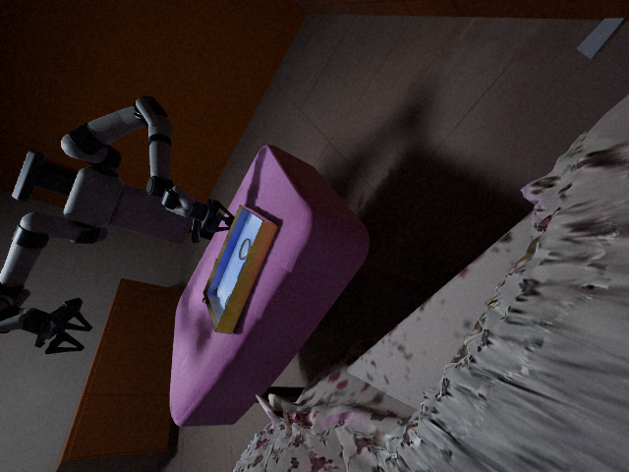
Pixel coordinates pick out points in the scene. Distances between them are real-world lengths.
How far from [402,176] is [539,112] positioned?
0.489 metres

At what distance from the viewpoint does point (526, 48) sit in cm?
95.2

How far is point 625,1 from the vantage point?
27.92 inches

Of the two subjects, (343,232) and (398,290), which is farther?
(398,290)

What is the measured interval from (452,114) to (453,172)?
268 mm

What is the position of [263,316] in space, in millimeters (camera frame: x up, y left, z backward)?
(-197, 125, -686)

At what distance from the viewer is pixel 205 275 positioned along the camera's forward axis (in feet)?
3.510

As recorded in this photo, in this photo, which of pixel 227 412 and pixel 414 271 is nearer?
pixel 227 412

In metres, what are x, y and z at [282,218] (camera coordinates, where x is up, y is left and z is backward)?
(0.043, 0.081, -0.702)

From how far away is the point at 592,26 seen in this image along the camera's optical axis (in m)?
0.813

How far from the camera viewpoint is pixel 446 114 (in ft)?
3.720

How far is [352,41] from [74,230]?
6.801 ft

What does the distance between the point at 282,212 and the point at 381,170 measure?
2.582 ft

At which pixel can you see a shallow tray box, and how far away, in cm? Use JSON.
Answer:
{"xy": [226, 271], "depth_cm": 89.6}

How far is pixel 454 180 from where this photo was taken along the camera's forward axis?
1011mm

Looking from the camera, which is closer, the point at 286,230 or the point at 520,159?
the point at 286,230

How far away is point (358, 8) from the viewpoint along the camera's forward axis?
6.517 ft

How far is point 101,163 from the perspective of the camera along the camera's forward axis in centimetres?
100.0
